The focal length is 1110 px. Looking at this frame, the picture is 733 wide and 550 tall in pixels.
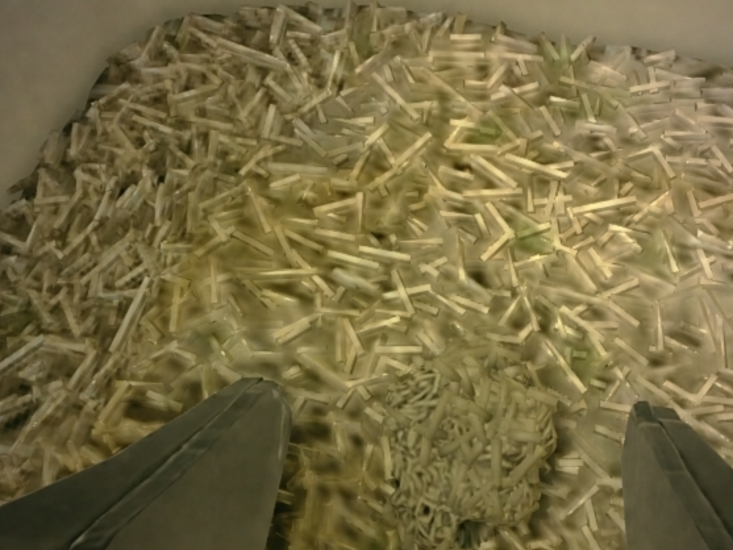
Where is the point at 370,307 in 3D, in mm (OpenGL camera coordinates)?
(1, -5, -165)

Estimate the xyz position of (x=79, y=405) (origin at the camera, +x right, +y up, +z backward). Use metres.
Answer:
(-0.041, -0.019, -0.159)

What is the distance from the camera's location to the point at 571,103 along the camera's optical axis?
6.81 inches

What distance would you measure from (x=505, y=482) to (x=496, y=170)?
0.157 ft

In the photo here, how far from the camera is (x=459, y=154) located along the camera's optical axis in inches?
6.80

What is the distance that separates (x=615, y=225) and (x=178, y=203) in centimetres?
6.7

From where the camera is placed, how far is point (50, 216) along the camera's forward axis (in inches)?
6.95

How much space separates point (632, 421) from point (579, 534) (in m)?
0.031

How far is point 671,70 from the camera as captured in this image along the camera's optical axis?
0.570ft

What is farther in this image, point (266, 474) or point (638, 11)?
point (638, 11)

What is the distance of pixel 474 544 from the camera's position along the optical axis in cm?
15.7

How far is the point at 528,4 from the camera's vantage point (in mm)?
171

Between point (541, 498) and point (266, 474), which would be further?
point (541, 498)

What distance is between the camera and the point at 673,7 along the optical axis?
0.543ft

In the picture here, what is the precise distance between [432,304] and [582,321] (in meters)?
0.023

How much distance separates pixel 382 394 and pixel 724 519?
0.225 ft

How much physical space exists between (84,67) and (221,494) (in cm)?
8.7

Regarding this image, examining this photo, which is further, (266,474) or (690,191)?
(690,191)

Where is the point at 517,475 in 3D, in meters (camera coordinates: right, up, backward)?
(0.021, -0.028, -0.154)

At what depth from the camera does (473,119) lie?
17.4 cm

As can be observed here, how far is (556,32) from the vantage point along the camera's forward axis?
0.175 m
